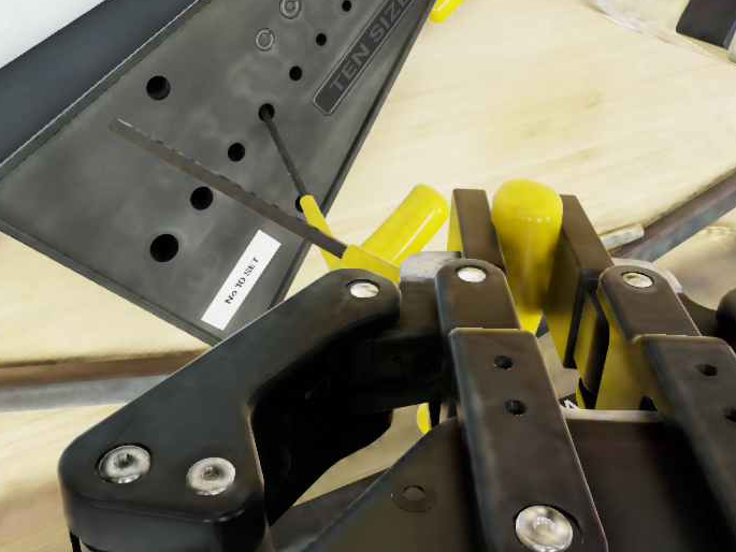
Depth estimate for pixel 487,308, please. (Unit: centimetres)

~11.7 cm

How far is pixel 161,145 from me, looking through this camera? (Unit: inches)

~7.9 in

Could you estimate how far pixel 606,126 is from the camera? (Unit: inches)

~16.5 in

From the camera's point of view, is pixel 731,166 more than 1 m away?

no

